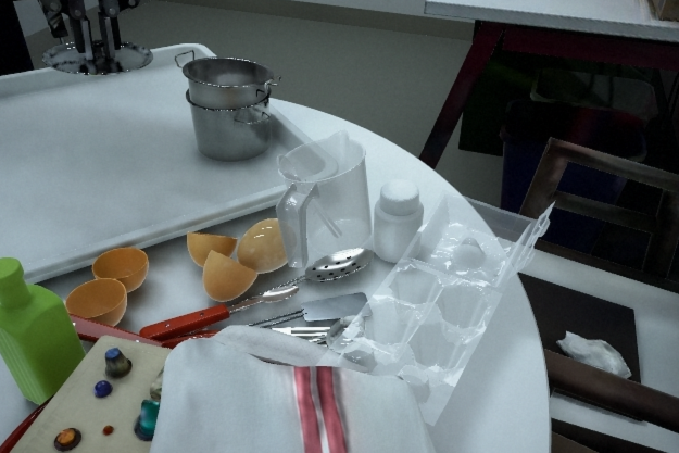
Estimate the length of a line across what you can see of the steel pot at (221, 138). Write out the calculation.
True size ≈ 8.7 cm
Edges: (193, 125), (270, 123)
Size in the image = √((270 - 193)² + (125 - 123)²) = 77 px
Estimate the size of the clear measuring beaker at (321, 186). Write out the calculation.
True size ≈ 10.9 cm
Edges: (317, 140), (327, 255)
Size in the image = √((327 - 317)² + (255 - 140)²) = 115 px
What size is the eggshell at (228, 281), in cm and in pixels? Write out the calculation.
True size ≈ 4.0 cm
Edges: (203, 269), (246, 291)
Size in the image = √((246 - 203)² + (291 - 269)²) = 48 px
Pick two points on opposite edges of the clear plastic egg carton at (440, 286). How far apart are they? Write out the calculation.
True size ≈ 9.2 cm
Edges: (398, 261), (491, 317)
Size in the image = √((491 - 398)² + (317 - 261)²) = 109 px
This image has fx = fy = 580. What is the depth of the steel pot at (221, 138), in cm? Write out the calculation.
Distance = focal length × true size / size in the image = 580 × 8.7 / 77 = 65.5 cm
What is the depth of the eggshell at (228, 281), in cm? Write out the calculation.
Distance = focal length × true size / size in the image = 580 × 4.0 / 48 = 48.3 cm
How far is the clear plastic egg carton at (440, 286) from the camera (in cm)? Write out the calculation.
Distance = focal length × true size / size in the image = 580 × 9.2 / 109 = 49.0 cm
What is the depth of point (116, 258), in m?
0.517
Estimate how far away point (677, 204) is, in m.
0.985
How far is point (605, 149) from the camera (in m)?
1.656
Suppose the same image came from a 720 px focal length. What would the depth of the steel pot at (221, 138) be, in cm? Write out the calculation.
Distance = focal length × true size / size in the image = 720 × 8.7 / 77 = 81.4 cm
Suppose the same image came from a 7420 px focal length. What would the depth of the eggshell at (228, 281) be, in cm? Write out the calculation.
Distance = focal length × true size / size in the image = 7420 × 4.0 / 48 = 618.3 cm
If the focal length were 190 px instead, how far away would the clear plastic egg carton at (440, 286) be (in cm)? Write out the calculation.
Distance = focal length × true size / size in the image = 190 × 9.2 / 109 = 16.0 cm
